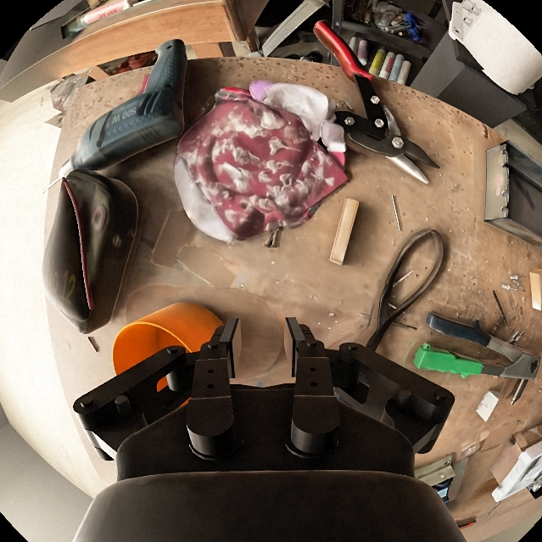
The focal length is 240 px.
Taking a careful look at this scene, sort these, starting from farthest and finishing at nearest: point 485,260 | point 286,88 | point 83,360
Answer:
point 83,360, point 485,260, point 286,88

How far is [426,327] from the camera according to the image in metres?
0.244

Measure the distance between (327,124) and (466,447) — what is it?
1.765ft

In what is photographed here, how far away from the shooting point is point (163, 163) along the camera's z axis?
26.3 centimetres

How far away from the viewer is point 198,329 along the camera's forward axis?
22.1 centimetres

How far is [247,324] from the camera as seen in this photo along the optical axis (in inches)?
10.67

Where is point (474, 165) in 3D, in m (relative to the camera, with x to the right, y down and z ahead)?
(0.253, -0.137, 0.212)

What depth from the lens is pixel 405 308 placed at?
0.235m

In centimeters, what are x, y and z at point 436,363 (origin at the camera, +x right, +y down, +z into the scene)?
(19.2, 10.4, 22.2)

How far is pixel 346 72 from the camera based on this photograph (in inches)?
8.22

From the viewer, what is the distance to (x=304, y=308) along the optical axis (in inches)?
10.26

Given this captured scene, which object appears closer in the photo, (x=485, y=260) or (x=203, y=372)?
(x=203, y=372)

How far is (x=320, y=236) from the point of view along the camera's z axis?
0.250 metres

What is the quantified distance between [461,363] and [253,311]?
0.871 feet

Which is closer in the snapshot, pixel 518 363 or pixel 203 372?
pixel 203 372

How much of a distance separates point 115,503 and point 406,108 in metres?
0.352

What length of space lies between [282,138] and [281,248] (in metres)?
0.114
